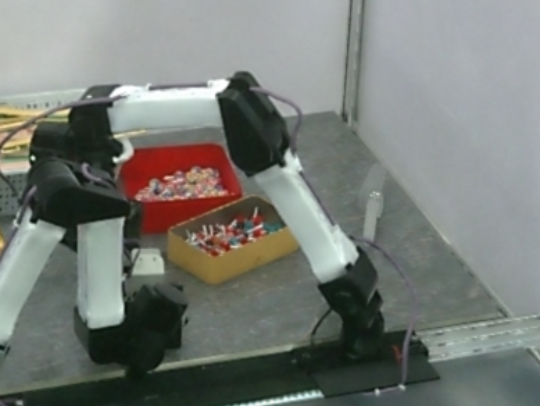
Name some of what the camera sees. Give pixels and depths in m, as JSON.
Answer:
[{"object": "clear plastic scoop", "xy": [371, 198], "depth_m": 4.288}]

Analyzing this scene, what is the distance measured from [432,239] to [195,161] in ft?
1.409

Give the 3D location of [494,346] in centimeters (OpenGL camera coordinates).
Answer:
(33.8, -21.6, -399.9)

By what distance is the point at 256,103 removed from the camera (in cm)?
383.9

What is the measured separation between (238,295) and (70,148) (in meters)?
0.379

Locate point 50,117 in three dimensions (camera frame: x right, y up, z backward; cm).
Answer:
(-36.0, 14.0, -434.1)

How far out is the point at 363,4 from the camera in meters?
4.568

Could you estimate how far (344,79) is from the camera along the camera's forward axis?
4.646 m

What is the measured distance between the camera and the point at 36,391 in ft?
12.637

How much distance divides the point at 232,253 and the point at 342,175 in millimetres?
399

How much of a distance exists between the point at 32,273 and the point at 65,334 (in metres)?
0.337

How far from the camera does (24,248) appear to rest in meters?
3.626

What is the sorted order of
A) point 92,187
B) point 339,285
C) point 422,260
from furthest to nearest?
point 422,260
point 339,285
point 92,187

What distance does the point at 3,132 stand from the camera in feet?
14.069

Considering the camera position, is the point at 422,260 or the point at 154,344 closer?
the point at 154,344

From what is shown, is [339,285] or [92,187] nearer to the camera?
[92,187]

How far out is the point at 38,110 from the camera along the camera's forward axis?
442.8 centimetres

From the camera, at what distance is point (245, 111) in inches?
148.18
